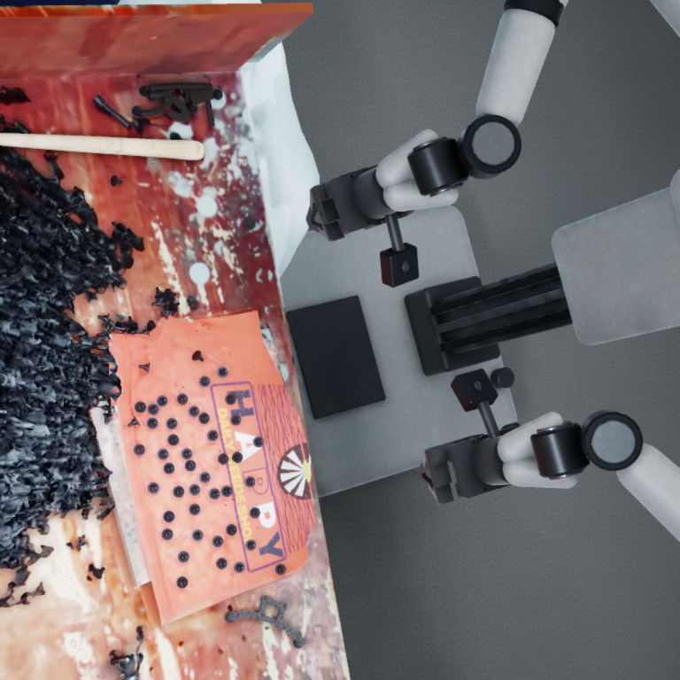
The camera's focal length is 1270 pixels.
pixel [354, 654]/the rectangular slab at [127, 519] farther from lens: pixel [354, 654]
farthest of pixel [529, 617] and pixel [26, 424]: pixel [529, 617]
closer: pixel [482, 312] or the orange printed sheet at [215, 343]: orange printed sheet at [215, 343]
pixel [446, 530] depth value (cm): 256
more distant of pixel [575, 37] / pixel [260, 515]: pixel [575, 37]
